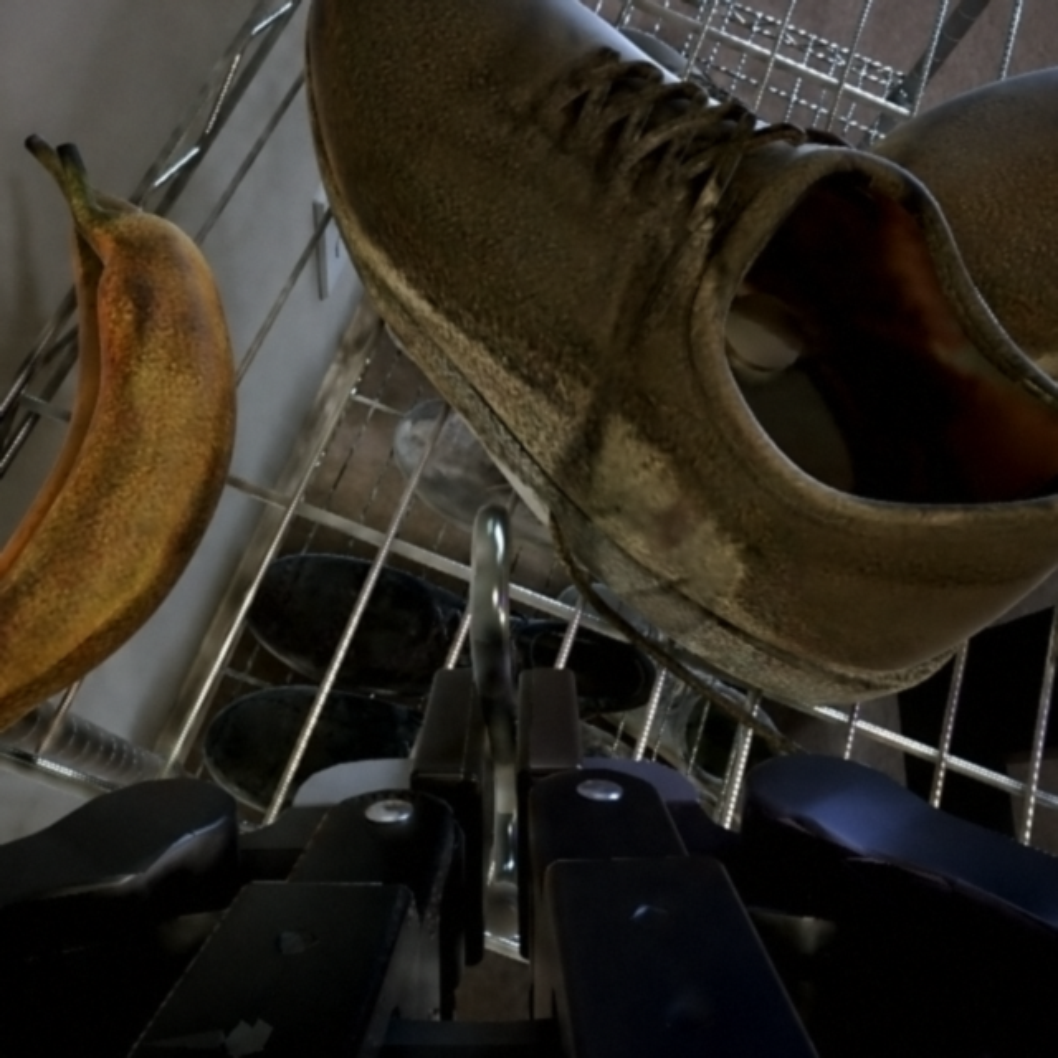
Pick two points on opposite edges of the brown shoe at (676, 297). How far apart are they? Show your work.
Physical size ≈ 12.6 cm
Edges: (477, 440), (875, 155)
Size in the image = √((875 - 477)² + (440 - 155)²) = 490 px
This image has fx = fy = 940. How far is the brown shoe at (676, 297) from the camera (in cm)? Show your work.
Depth = focal length · physical size / size in the image = 940 · 12.6 / 490 = 24.2 cm
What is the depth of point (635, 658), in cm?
63.7
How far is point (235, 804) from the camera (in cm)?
8.4
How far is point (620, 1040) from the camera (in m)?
0.048
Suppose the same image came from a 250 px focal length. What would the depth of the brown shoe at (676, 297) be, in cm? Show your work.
Depth = focal length · physical size / size in the image = 250 · 12.6 / 490 = 6.4 cm
